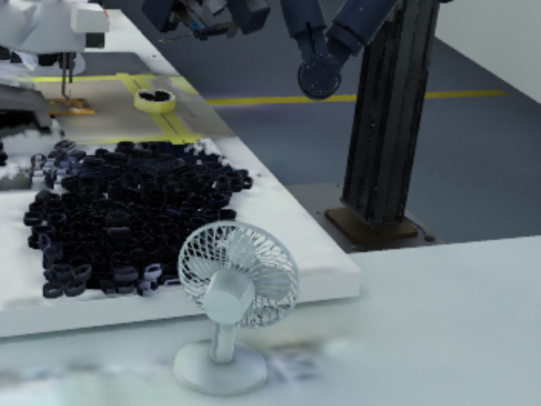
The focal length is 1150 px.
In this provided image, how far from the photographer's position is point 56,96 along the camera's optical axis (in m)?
2.512

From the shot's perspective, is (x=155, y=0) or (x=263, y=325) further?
(x=155, y=0)

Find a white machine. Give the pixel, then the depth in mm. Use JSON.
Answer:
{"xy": [29, 8], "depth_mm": 2231}

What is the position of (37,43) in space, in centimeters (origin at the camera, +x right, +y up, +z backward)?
(-45.4, 31.1, -227.1)

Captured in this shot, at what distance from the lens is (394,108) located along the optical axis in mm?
2715

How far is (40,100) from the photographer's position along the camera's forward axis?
2.405 m

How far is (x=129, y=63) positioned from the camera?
2.761m

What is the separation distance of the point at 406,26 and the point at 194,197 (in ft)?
2.675

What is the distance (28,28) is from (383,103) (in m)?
0.876

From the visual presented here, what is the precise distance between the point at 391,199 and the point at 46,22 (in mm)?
1012

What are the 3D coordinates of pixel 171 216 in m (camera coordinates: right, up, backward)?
(-0.172, -0.023, -2.012)

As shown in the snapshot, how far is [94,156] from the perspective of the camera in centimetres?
221.4

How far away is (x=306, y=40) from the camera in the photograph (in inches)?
81.74

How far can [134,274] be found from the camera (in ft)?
5.893

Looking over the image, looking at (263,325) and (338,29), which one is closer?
(263,325)

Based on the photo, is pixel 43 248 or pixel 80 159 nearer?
pixel 43 248

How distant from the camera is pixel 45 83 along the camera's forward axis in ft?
8.443

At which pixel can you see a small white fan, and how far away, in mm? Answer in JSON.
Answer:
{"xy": [238, 376], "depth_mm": 1685}

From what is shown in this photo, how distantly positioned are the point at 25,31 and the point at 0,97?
0.572ft
